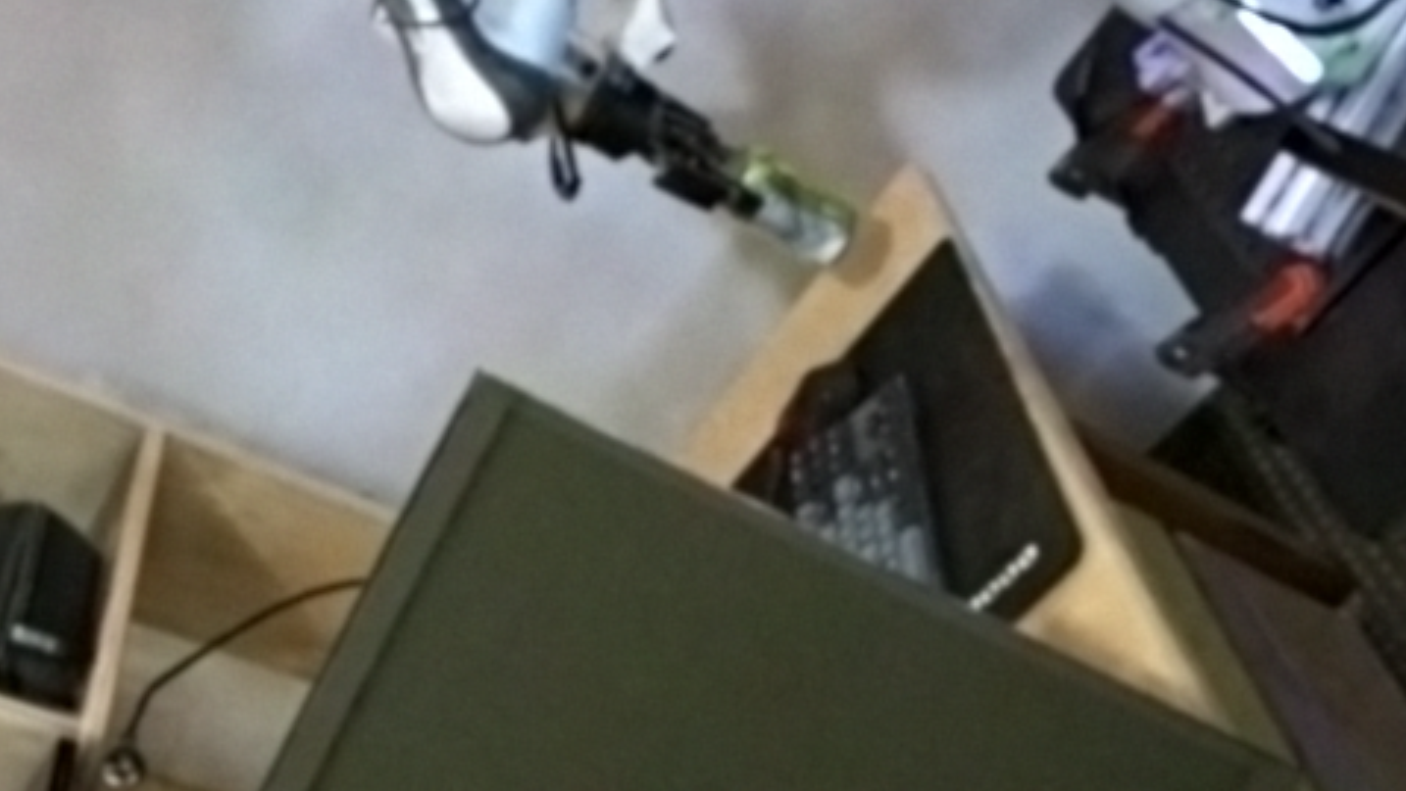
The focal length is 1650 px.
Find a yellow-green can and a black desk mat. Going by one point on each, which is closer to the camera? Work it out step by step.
Yellow-green can: pixel (819, 227), depth ~ 140.3 cm
Black desk mat: pixel (1004, 501), depth ~ 119.9 cm
Compare the depths: 119.9 < 140.3
Answer: black desk mat
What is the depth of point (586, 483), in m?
0.634
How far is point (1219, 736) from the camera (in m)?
0.729
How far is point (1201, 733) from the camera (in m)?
0.727
